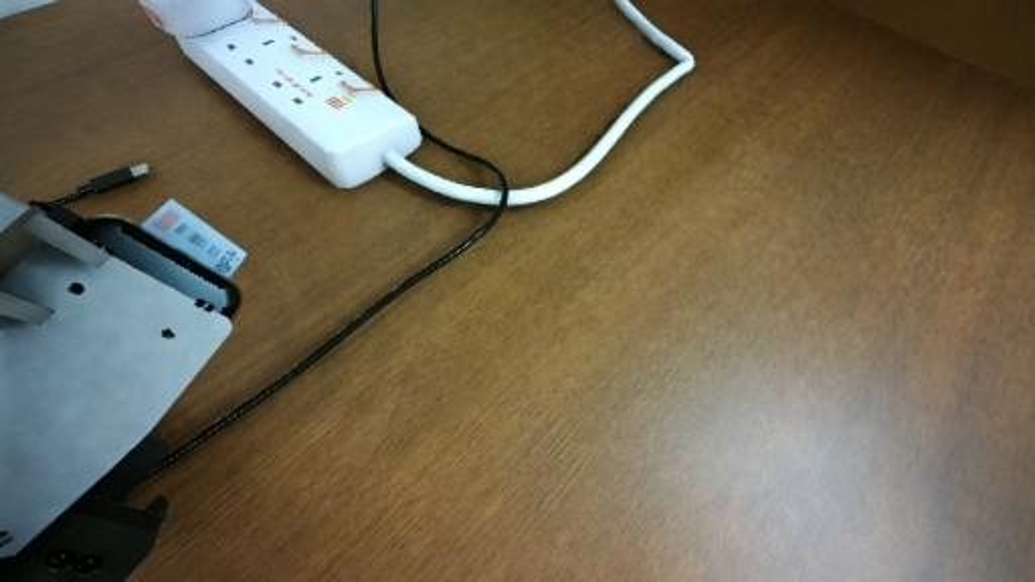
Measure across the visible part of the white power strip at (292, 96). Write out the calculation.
Physical size ≈ 6.6 cm
Edges: (267, 126), (329, 54)
Apparent size = √((329 - 267)² + (126 - 54)²) = 95 px
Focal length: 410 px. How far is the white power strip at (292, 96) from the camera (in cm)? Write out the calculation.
Depth = focal length · physical size / apparent size = 410 · 6.6 / 95 = 28.5 cm
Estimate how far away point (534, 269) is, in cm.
23.2
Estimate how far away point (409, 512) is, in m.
0.170
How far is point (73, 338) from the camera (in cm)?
9.4
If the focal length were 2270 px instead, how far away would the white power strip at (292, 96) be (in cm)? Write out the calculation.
Depth = focal length · physical size / apparent size = 2270 · 6.6 / 95 = 157.7 cm
